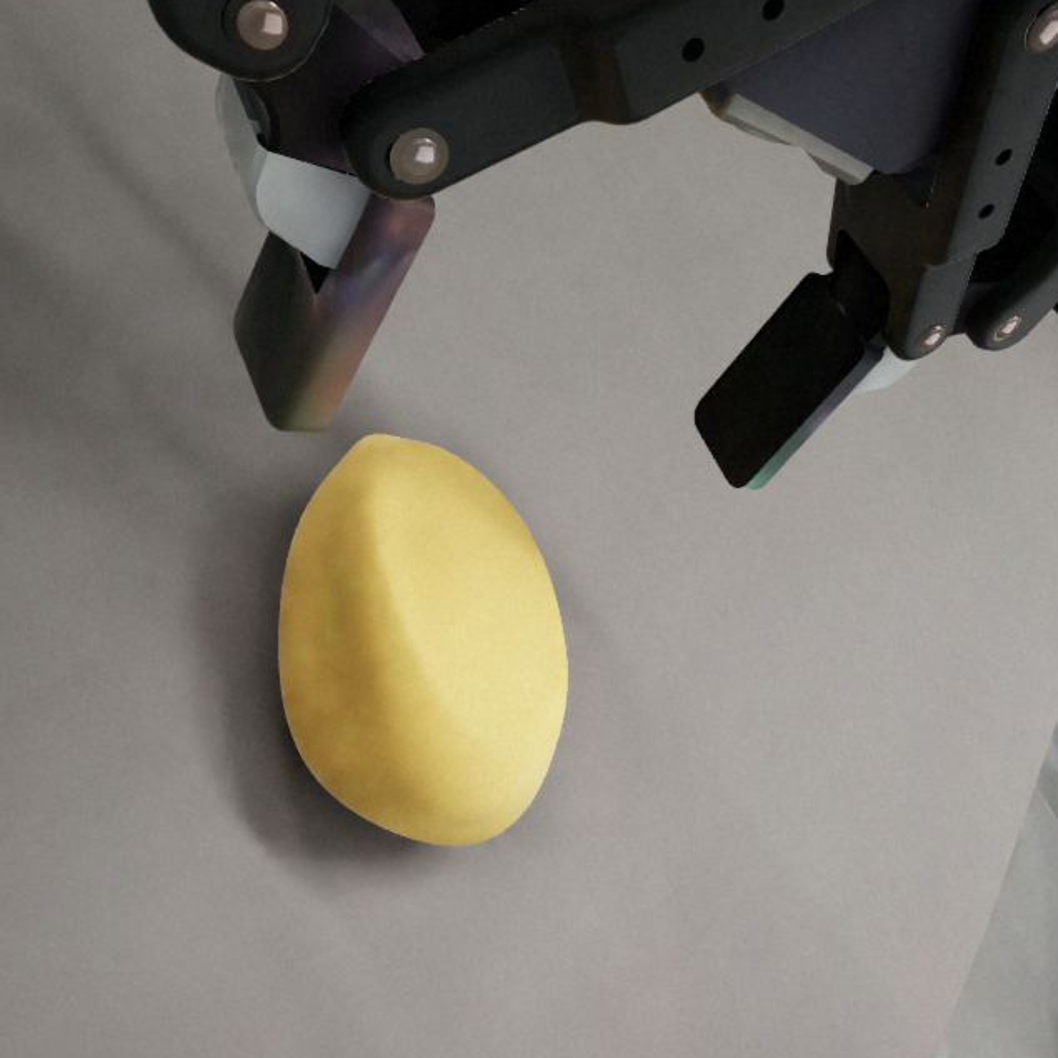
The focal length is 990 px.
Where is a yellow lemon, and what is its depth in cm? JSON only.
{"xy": [449, 695], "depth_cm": 17.3}
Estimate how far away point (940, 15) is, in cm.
11.8
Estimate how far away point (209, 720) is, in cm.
18.7
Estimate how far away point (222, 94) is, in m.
0.107
